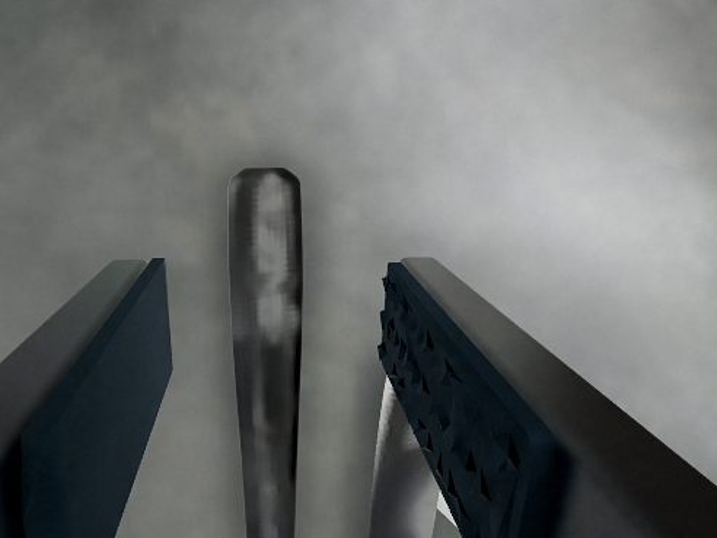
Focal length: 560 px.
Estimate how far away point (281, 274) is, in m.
0.12
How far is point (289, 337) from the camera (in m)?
0.12
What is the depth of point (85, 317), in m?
0.07
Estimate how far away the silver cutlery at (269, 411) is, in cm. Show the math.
True span ≈ 1.4 cm
Edges: (237, 411), (299, 411)
Span in the image = 299 − 237 = 62 px
Depth = focal length × true span / span in the image = 560 × 1.4 / 62 = 12.6 cm
